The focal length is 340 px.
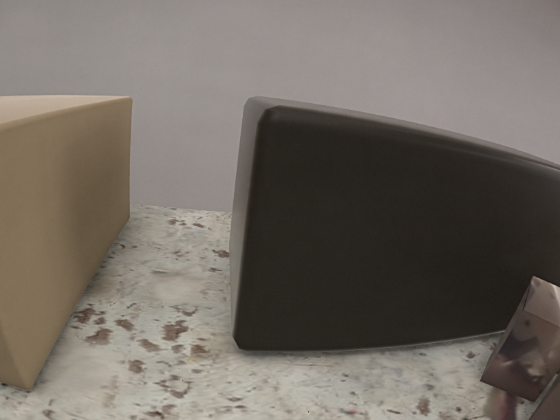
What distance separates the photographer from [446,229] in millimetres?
148

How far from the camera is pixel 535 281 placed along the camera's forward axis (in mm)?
148

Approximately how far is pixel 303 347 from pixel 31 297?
13.0 cm

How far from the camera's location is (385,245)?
145 millimetres

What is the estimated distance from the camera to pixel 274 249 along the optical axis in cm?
13.7

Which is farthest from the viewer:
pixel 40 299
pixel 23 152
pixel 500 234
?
pixel 500 234

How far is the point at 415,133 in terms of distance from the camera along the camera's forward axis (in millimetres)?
132

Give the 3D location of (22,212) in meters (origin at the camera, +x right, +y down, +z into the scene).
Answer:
(-0.100, 0.001, 0.104)

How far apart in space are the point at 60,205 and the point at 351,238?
0.450 ft

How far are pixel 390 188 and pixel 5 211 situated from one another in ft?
0.491

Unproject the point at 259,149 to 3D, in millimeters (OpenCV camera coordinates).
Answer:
(-8, -23, 125)

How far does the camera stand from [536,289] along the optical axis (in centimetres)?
14.4

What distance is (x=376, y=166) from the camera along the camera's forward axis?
131mm

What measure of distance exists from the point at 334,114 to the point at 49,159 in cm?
12.4

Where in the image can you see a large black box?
(441,266)

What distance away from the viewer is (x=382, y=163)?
0.429 ft

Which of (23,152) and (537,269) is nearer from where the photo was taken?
(23,152)

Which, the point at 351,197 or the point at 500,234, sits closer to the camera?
the point at 351,197
